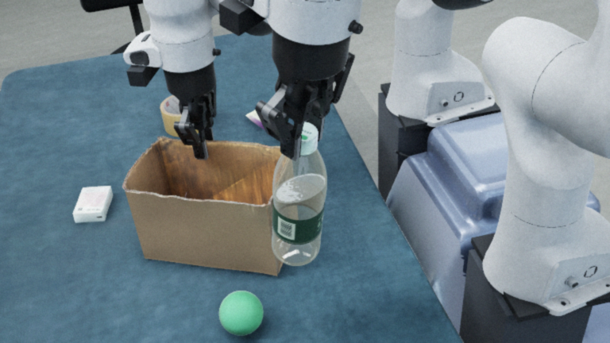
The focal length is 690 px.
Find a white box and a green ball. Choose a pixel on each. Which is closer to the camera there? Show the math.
White box: at (87, 205), depth ≈ 122.1 cm
Green ball: at (242, 318), depth ≈ 96.4 cm
Depths: 96.4 < 122.1
Closer: green ball
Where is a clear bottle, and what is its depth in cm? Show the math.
Pixel: (294, 215)
Edge pixels: (272, 206), (323, 207)
Apparent size = sqrt((323 - 272)^2 + (207 - 206)^2) = 51 px
True size ≈ 6.2 cm
Distance = focal length * true size / apparent size = 690 * 6.2 / 51 = 83.9 cm
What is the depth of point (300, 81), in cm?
66.4
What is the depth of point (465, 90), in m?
1.381
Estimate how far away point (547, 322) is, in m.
1.032
